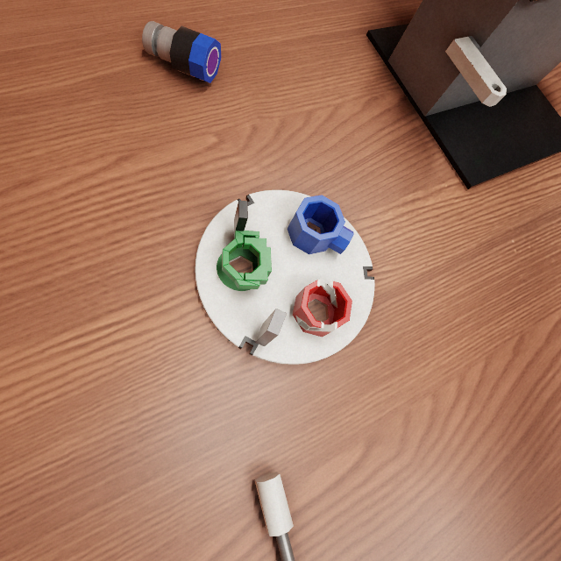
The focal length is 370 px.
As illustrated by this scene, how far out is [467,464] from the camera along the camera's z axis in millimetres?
286

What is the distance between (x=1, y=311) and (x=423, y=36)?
17.05 inches

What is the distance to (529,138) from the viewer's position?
0.421 meters

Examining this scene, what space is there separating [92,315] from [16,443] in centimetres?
8.7

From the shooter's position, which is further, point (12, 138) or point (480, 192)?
point (480, 192)

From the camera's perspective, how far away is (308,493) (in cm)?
25.3

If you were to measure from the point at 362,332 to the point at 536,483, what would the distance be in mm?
182

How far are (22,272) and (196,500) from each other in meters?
0.195

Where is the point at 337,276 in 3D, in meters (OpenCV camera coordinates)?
(0.048, -0.003, 0.307)

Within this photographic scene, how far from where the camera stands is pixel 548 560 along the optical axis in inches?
10.89

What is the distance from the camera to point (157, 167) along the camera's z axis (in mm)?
307

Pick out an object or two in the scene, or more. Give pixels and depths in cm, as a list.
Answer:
- pin (280,520): 22.9 cm
- white disc (265,302): 28.5 cm
- blue cylinder (202,53): 31.4 cm

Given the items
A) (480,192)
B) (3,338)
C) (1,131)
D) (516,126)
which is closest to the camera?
(3,338)

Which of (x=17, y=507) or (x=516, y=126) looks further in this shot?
(x=516, y=126)

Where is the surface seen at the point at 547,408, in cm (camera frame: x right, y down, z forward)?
(23.2, 11.1, 32.0)

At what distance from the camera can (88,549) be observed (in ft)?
0.708

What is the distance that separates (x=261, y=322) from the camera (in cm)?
27.9

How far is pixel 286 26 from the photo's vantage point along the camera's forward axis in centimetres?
39.9
